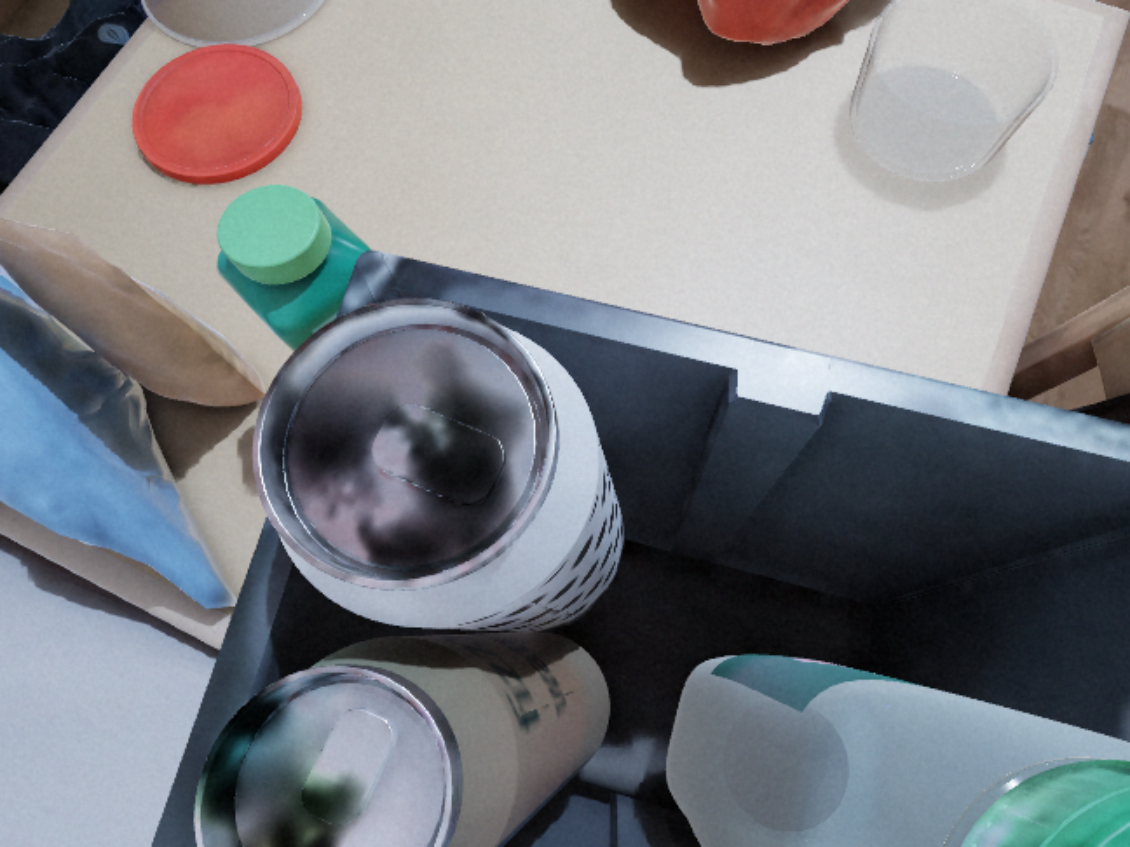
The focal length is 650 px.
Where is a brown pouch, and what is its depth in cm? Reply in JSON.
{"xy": [103, 319], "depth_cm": 43.2}
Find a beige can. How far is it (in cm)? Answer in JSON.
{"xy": [318, 806], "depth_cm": 11.5}
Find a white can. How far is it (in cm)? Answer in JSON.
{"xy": [374, 464], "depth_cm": 12.0}
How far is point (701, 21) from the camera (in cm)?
64.8
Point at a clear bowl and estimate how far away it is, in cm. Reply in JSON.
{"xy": [940, 105], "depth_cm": 60.8}
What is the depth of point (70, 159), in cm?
61.5
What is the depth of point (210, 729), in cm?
14.1
